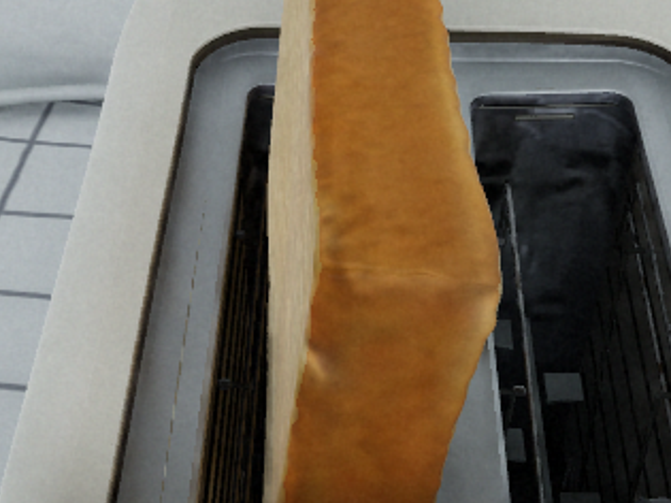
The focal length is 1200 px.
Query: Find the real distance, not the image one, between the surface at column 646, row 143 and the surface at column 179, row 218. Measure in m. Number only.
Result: 0.084
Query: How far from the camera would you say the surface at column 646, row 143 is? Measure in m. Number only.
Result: 0.214
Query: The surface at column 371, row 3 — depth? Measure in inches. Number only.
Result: 5.7
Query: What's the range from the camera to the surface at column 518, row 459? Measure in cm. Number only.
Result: 23.6
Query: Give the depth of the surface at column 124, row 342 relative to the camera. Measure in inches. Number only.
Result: 6.7
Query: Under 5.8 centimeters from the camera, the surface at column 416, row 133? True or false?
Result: false
